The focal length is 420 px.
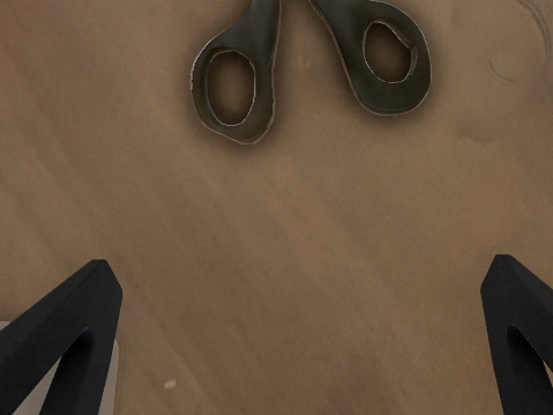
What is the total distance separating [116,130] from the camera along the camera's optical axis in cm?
17.2

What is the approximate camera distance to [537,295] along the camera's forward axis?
7.5 centimetres

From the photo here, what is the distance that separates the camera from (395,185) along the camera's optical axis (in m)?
0.159

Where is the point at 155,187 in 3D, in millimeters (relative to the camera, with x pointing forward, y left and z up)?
(169, 47, 8)

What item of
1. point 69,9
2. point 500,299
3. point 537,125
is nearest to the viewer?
point 500,299

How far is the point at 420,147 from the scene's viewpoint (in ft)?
0.519

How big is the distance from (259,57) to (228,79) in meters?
0.017

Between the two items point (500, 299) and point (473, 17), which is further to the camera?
point (473, 17)

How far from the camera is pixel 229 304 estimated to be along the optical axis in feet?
0.541

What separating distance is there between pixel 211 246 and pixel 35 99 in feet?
0.301

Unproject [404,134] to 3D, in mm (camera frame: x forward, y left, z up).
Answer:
(159, -50, 28)

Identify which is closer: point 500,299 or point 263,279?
point 500,299

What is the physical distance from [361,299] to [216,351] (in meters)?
0.060

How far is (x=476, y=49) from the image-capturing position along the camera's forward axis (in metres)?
0.157

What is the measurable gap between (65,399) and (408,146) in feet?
0.434

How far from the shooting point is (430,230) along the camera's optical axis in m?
0.157

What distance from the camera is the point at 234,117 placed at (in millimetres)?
166
